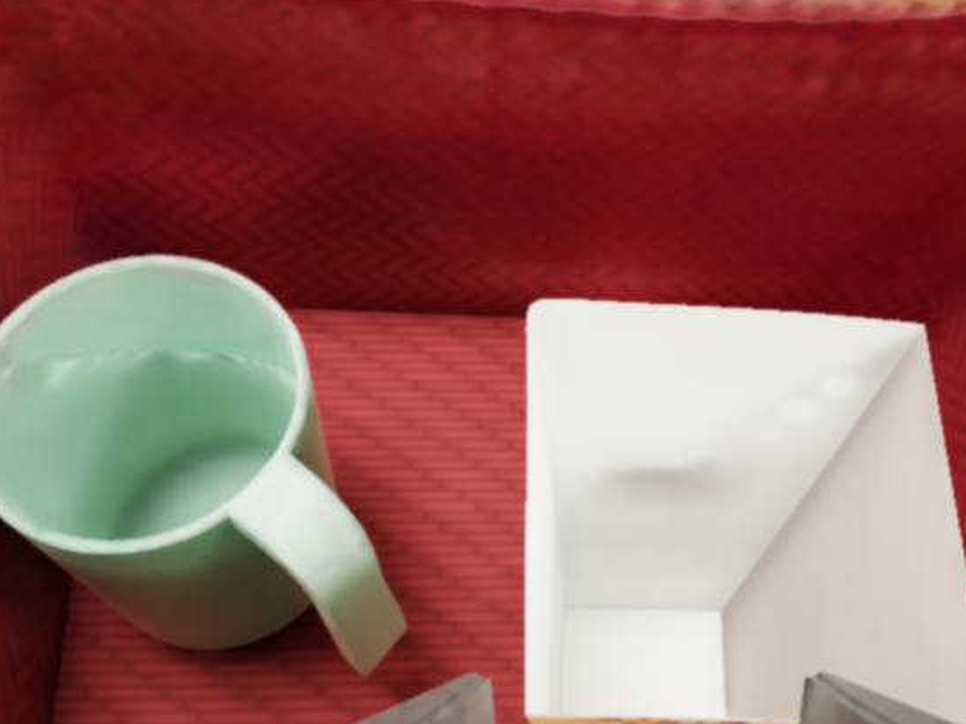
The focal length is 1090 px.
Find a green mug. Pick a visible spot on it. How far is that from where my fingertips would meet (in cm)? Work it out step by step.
Where the fingertips would meet: at (647, 705), depth ~ 12.2 cm
Green mug: at (185, 365), depth ~ 34.7 cm
Ahead = object depth - fingertip depth = 34.7 - 12.2 = 22.5 cm
Right of the fingertips ~ -14.4 cm
Down from the fingertips ~ -4.3 cm
Distance = sqrt(ahead**2 + right**2 + down**2) = sqrt(22.5**2 + (-14.4)**2 + (-4.3)**2) = 27.1 cm
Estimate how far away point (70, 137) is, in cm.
35.4
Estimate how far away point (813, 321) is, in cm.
25.2
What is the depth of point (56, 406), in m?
0.319
